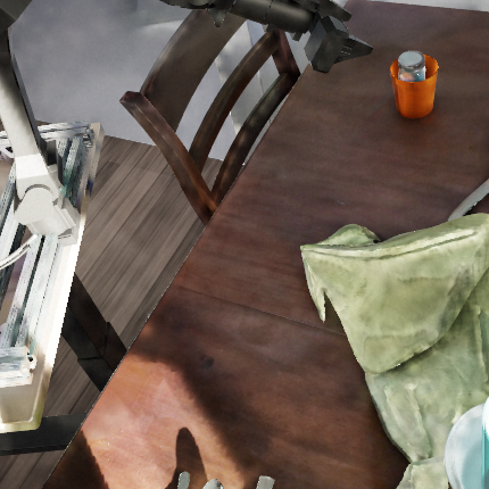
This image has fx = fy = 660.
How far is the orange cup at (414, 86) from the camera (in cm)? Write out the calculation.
Real span ≈ 6.8 cm
Edge pixels: (393, 90), (435, 83)
Apparent span = √((435 - 393)² + (90 - 83)²) = 43 px
Distance from the camera = focal length × real span / apparent span = 660 × 6.8 / 43 = 104.4 cm
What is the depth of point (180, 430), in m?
0.817
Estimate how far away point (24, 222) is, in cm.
96.2
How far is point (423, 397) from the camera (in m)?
0.759
